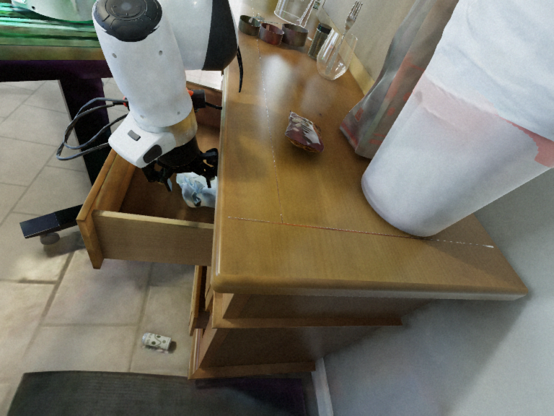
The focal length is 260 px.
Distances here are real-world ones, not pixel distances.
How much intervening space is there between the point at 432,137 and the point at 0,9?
898 millimetres

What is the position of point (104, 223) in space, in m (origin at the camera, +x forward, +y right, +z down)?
(0.421, -0.275, 0.025)

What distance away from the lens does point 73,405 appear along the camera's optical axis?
79.3cm

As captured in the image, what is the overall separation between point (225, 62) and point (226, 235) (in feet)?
0.885

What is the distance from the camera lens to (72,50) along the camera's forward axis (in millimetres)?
639

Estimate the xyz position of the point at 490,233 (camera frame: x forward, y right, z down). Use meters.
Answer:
(0.502, 0.405, 0.049)

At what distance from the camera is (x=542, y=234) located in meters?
0.427

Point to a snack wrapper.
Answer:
(307,133)

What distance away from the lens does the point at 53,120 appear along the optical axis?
1471 millimetres

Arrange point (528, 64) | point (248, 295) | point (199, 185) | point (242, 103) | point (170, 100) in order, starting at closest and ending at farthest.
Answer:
point (528, 64)
point (170, 100)
point (248, 295)
point (242, 103)
point (199, 185)

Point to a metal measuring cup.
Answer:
(272, 35)

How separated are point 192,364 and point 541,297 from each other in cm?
93.4

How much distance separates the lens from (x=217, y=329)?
1.872 feet

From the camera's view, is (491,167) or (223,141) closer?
(491,167)

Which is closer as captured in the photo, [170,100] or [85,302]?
[170,100]

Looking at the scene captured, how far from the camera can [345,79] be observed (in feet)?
2.575

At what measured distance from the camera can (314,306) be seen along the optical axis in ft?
1.705

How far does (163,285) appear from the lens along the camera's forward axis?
1098 millimetres

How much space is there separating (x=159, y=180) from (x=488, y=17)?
528 millimetres

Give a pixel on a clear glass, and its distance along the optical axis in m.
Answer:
(338,55), 0.675 m
